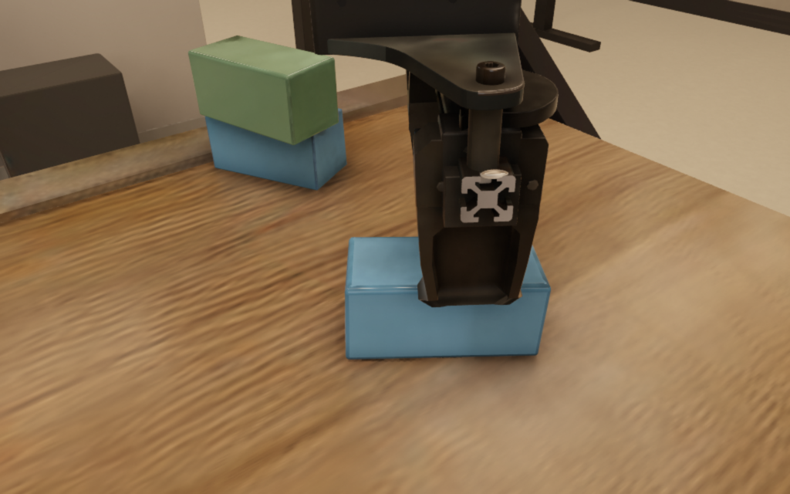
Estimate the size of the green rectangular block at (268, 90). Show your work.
Actual size ≈ 6.7 cm
Edges: (192, 73), (337, 106)
Size in pixels = √((337 − 192)² + (106 − 73)²) = 149 px
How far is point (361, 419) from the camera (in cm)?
17.8
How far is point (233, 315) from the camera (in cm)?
21.7
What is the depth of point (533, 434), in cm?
17.3
